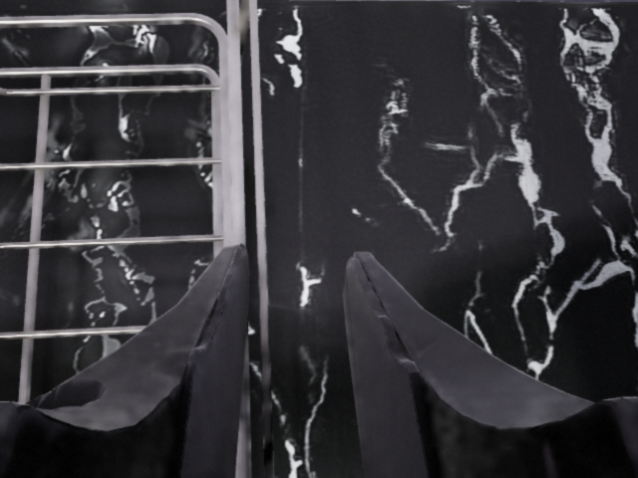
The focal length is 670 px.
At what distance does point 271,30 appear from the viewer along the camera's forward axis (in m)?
0.292

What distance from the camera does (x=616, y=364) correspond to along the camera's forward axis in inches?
9.92

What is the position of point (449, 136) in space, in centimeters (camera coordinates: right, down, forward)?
(5.4, -4.3, 27.9)

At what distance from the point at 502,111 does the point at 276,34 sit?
0.103 meters

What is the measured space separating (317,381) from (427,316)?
14.7 cm

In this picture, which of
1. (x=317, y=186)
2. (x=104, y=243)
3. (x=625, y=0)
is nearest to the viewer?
(x=104, y=243)

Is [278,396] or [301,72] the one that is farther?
[301,72]

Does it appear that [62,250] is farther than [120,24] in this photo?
Yes

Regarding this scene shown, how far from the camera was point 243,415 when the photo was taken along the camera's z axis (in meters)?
0.162

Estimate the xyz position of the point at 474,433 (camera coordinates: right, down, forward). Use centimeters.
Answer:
(1.4, 1.8, 6.2)

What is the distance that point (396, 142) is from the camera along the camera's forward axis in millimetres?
277

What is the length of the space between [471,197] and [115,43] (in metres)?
0.165

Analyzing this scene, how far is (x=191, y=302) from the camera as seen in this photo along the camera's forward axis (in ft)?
0.361

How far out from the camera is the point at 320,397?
24.4 centimetres

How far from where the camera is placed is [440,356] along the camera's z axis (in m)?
0.090

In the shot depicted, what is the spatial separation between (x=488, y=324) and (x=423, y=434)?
182 millimetres

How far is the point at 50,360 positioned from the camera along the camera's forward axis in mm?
244
